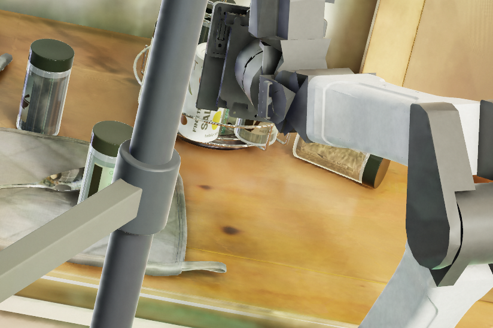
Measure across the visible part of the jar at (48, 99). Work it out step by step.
Real size ~ 4.3 cm
Edge pixels: (21, 94), (64, 102)
Apparent size = sqrt((64 - 21)**2 + (102 - 94)**2) = 44 px
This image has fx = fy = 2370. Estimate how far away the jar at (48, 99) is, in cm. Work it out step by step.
Distance from the camera = focal length * real size / apparent size = 2370 * 4.3 / 44 = 231.6 cm
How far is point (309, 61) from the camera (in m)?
2.04
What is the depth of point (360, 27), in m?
2.55
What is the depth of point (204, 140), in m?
2.35
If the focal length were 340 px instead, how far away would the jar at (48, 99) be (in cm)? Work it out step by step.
Distance from the camera = focal length * real size / apparent size = 340 * 4.3 / 44 = 33.2 cm
